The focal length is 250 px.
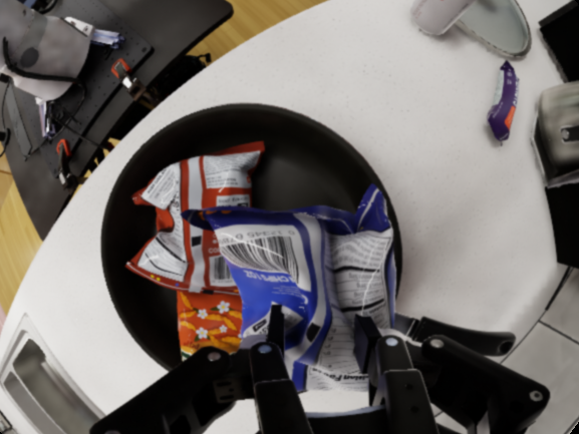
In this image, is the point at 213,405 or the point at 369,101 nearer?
the point at 213,405

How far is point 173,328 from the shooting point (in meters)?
0.246

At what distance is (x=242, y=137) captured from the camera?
23.1 cm

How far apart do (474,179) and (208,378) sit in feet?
1.074

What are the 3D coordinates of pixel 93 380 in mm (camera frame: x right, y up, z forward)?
(-347, -295, 274)

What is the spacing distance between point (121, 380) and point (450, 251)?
512 millimetres

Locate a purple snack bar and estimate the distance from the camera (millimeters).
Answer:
(498, 109), 219 millimeters

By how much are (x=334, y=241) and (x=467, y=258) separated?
0.232 m

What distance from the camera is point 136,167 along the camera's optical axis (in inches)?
7.55

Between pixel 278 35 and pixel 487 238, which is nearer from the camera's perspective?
pixel 278 35

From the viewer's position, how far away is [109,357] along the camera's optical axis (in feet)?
0.878

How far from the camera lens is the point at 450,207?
249 mm

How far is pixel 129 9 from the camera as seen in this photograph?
0.969 feet

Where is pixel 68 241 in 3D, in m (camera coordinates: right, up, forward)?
(-0.311, -0.036, 0.251)

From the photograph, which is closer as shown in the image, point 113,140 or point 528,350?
point 528,350

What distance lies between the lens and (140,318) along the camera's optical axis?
8.53 inches

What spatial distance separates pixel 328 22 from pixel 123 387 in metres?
0.604

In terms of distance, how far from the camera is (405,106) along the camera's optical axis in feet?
0.782
